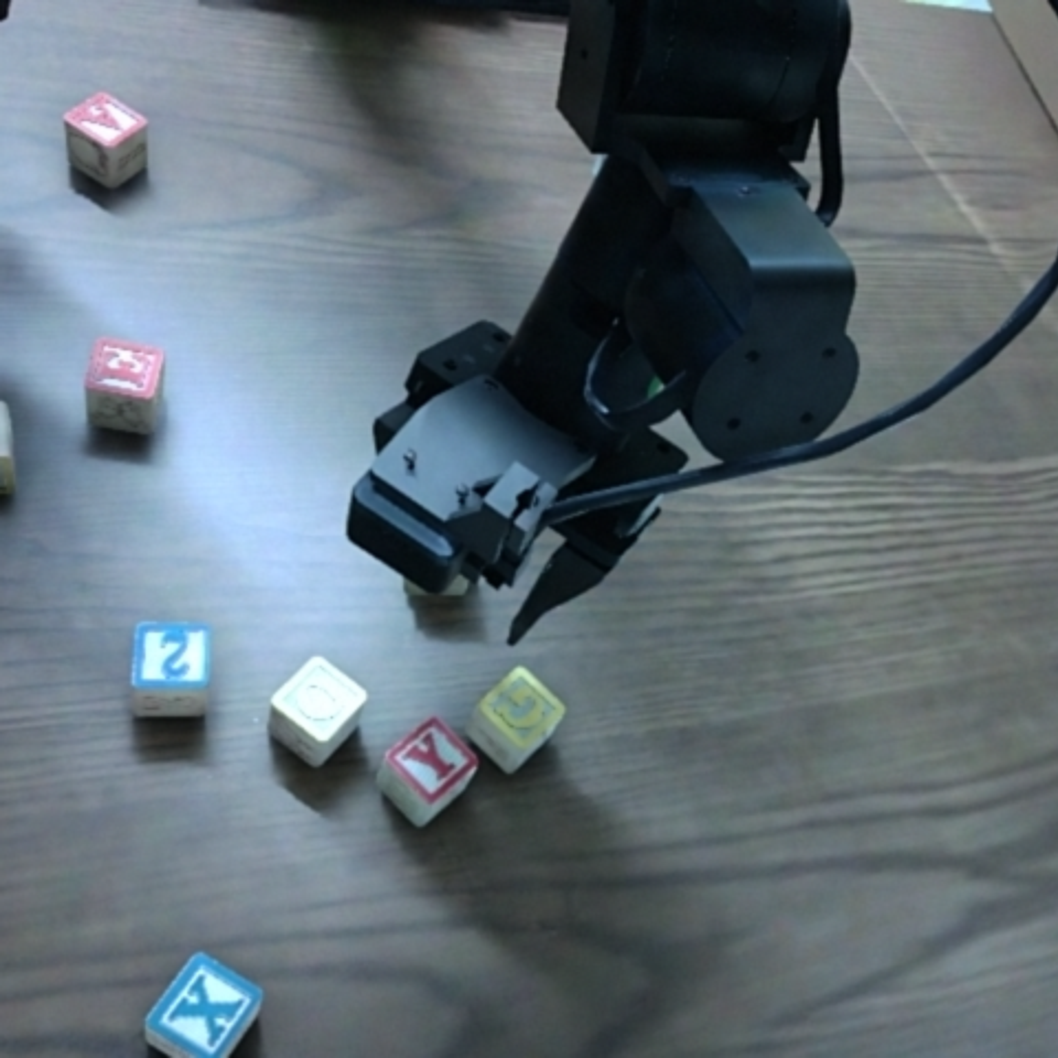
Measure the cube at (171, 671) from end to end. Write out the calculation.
Physical size ≈ 4.0 cm
Opposite edges: (171, 624), (171, 716)
Size in pixels = 716 - 624 = 92 px
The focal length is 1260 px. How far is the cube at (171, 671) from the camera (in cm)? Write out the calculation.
Distance = focal length × physical size / size in pixels = 1260 × 4.0 / 92 = 54.8 cm
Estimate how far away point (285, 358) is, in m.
0.662
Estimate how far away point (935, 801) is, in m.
0.660
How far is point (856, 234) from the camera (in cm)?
87.9
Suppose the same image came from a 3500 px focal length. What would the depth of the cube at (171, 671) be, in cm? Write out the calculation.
Distance = focal length × physical size / size in pixels = 3500 × 4.0 / 92 = 152.2 cm
